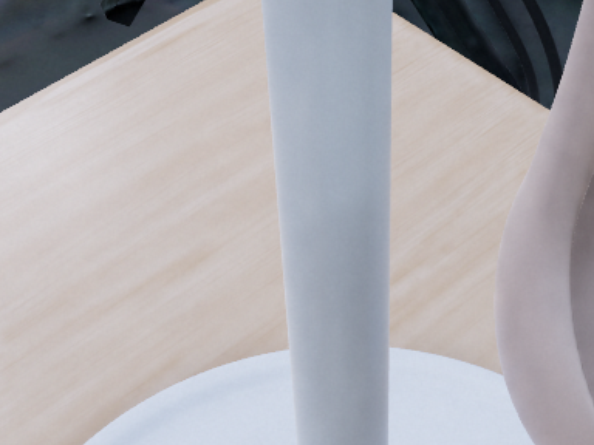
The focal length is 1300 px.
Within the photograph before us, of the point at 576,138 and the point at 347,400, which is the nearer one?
the point at 576,138

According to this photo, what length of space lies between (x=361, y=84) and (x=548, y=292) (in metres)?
0.052

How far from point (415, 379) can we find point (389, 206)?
20.4 cm

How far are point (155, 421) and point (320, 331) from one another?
0.601 feet

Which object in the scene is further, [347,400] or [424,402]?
[424,402]

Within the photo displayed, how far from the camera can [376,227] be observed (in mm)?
218

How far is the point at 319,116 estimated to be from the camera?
196 mm

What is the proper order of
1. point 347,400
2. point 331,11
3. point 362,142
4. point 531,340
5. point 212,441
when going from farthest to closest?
point 212,441
point 347,400
point 531,340
point 362,142
point 331,11

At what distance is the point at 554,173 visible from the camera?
8.24 inches

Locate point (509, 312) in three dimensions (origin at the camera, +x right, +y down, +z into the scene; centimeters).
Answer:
(3.8, 1.6, 22.9)

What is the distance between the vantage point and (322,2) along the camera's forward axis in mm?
181

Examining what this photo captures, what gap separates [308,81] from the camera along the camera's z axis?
19.2 cm

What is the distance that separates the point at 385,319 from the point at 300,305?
0.70 inches

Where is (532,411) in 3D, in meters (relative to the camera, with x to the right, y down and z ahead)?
(0.042, 0.033, 0.229)

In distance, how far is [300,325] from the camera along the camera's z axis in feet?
0.777

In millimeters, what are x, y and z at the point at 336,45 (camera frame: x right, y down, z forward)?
(6, -26, 186)

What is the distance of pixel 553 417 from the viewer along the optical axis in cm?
22.3

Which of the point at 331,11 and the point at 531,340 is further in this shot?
the point at 531,340

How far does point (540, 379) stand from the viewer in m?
0.222

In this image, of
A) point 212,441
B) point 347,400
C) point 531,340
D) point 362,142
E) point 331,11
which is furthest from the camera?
point 212,441

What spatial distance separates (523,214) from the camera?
22.4 cm

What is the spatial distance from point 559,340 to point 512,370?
0.017 metres

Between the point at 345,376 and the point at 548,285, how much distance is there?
4.6cm
